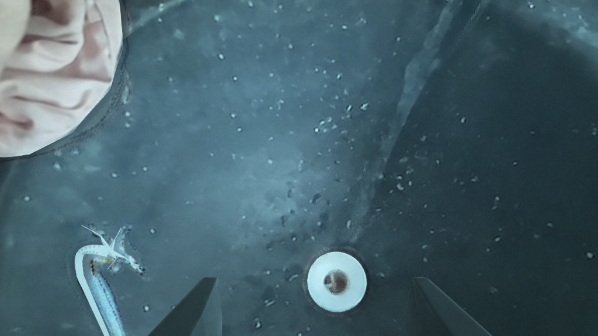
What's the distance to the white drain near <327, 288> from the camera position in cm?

52.6 cm

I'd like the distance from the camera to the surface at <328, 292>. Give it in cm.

52.1 cm

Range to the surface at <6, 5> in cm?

29.2 cm

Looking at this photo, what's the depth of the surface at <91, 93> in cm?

32.2 cm

